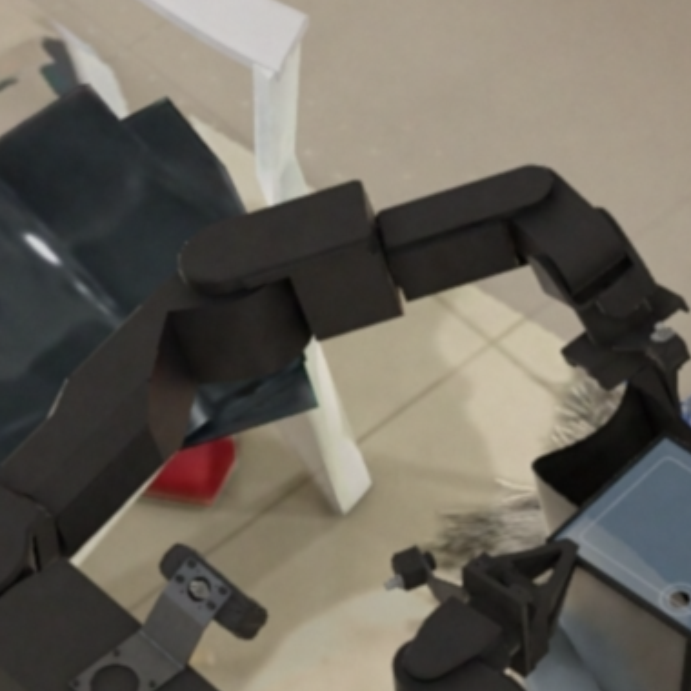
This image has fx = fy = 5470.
Q1. distance from the spot at pixel [171, 362] to the spot at pixel [310, 371]?
[A] 11.1 metres
[B] 5.3 metres
[C] 2.5 metres
[D] 1.2 metres
A1. [D]

Q2. Give me the direct distance from the spot at pixel [626, 393] to the spot at pixel [513, 530].
[A] 1.2 metres
[B] 0.5 metres
[C] 0.8 metres
A2. [A]

Q3. Depth-wise, which is further back, the spot at pixel [310, 371] or the spot at pixel [37, 617]?
[A] the spot at pixel [37, 617]
[B] the spot at pixel [310, 371]
A3. [B]

Q4. Could you estimate how far the spot at pixel [513, 530] is from the camera?
[A] 5.9 metres
[B] 4.0 metres
A4. [A]

Q5. Work out whether the spot at pixel [339, 446] or the spot at pixel [504, 599] is the more distant one.
[A] the spot at pixel [339, 446]
[B] the spot at pixel [504, 599]
A5. [A]

Q6. Can you tell how far the spot at pixel [171, 362] is from the camera?
[A] 4.6 metres
[B] 6.8 metres
[C] 3.1 metres
[D] 2.1 metres
A6. [A]

Q7. depth from camera for the spot at pixel [626, 393]
[A] 1.4 metres
[B] 2.5 metres
[C] 4.6 metres
[D] 0.8 metres
A7. [C]

